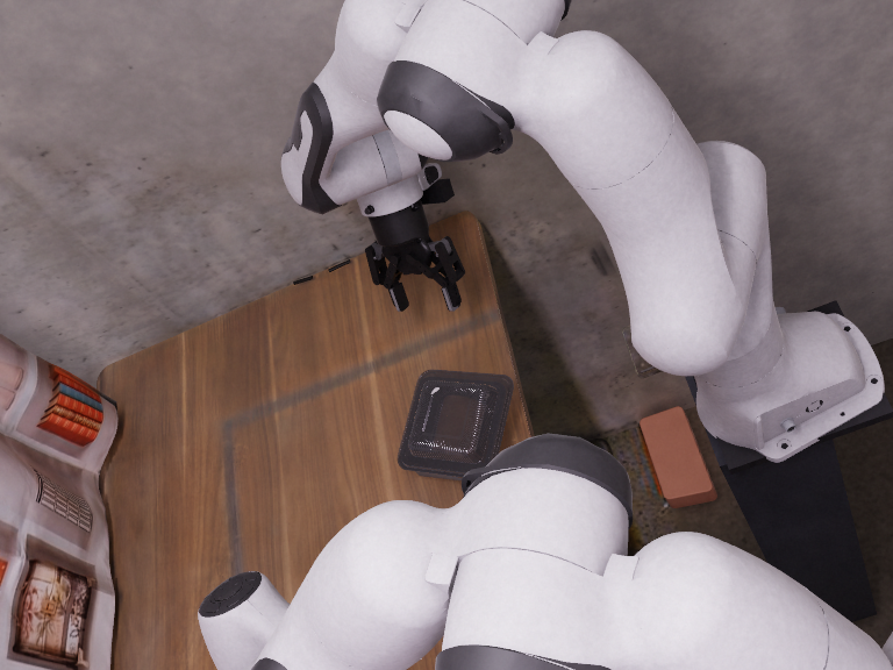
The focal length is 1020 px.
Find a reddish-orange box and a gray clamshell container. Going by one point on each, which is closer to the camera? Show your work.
Reddish-orange box: pixel (681, 483), depth ≈ 213.7 cm
Gray clamshell container: pixel (465, 435), depth ≈ 135.2 cm
Comparison: 135.2 < 213.7
Closer: gray clamshell container
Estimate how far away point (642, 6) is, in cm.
138.6
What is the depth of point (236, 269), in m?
1.687
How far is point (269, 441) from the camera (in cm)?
158.6
